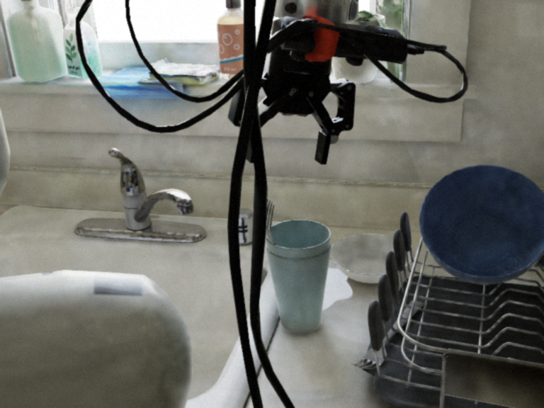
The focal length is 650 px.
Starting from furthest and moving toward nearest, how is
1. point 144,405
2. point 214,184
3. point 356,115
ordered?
point 214,184, point 356,115, point 144,405

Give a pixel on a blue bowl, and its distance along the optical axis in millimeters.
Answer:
[455,222], 928 millimeters

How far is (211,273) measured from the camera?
1.123 meters

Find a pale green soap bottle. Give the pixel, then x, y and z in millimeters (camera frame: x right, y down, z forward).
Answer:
[30,36], at (-437, -303, 1169)

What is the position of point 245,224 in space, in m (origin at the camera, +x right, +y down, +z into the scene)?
(-0.046, 0.035, 1.120)

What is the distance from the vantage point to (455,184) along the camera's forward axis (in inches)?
36.10

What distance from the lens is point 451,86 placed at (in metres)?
1.052

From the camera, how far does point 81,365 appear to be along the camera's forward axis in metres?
0.311

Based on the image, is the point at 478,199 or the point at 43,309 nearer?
the point at 43,309

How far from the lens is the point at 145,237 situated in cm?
116.8

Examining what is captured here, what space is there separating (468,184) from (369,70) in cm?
28.1

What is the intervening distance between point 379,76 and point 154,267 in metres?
0.523

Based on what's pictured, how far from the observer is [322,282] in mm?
874

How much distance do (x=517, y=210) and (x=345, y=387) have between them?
35.2 centimetres

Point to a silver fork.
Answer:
(367, 356)

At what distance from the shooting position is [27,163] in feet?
4.485

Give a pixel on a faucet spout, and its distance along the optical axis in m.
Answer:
(181, 197), 0.953 m

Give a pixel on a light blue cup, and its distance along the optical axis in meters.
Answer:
(302,288), 0.859 meters

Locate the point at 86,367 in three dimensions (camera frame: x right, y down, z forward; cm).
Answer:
(-8.9, 7.9, 31.1)

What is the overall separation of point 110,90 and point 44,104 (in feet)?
0.583

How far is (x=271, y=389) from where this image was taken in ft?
2.626

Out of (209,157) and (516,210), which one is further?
(209,157)
